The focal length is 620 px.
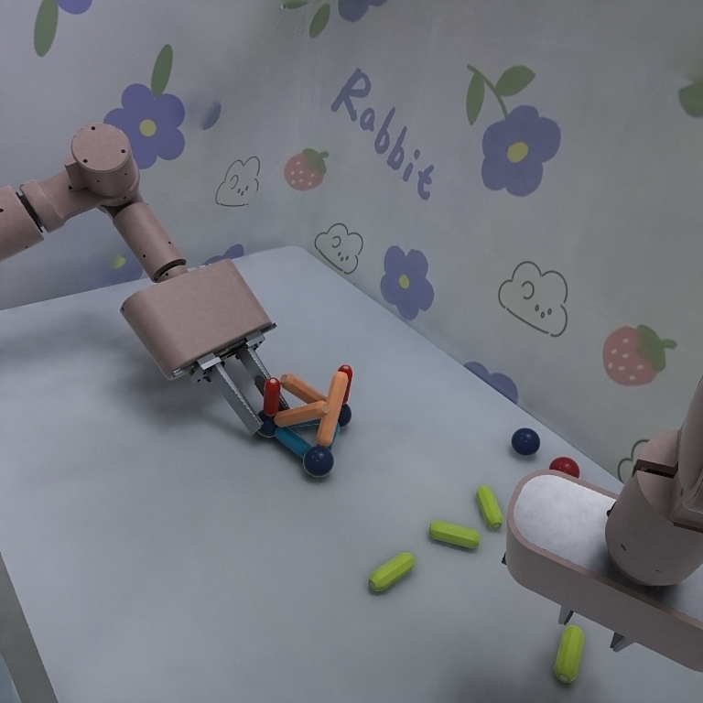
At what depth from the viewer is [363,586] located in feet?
1.884

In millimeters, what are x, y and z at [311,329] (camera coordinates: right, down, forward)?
(-59, -33, 914)

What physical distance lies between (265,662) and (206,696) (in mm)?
52

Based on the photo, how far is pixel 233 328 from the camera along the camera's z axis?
710 millimetres

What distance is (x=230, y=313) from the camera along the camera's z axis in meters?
0.716

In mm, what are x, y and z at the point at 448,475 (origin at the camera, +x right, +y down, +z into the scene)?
(111, 142, 703)

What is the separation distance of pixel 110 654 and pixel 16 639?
3.039 ft

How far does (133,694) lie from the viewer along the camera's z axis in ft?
1.555

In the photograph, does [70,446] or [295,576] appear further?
[70,446]

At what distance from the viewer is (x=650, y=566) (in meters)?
0.296

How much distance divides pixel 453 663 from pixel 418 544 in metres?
0.121

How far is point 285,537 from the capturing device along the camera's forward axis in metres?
0.608

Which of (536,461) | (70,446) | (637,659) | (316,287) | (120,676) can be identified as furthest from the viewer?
(316,287)

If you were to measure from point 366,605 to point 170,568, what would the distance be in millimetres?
182

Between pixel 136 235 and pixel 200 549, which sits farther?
pixel 136 235

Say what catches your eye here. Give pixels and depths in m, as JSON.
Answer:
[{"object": "dark blue ball", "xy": [313, 459], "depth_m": 0.657}, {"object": "orange stick", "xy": [316, 408], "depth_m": 0.641}, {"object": "yellow green stick", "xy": [492, 511], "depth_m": 0.644}]

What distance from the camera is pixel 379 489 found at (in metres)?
0.674

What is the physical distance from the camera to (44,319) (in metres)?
0.853
